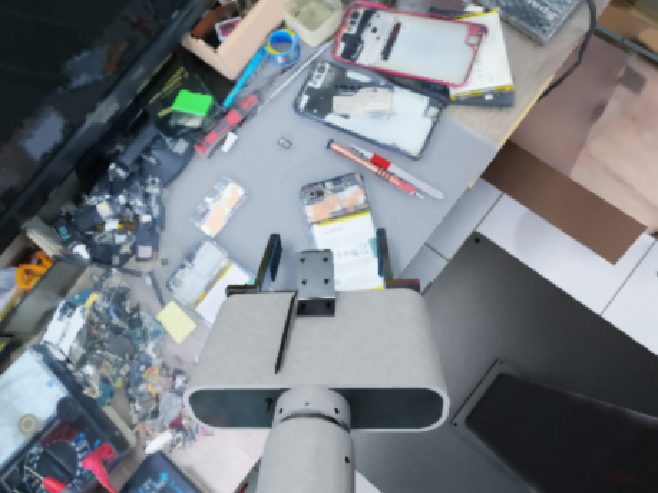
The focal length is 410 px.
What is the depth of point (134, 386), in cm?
44.0
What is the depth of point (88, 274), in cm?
47.4
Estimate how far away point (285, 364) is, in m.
0.256
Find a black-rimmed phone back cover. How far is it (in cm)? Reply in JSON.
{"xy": [407, 113], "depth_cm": 46.2}
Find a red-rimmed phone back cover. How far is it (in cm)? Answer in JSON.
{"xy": [437, 52], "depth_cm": 46.3}
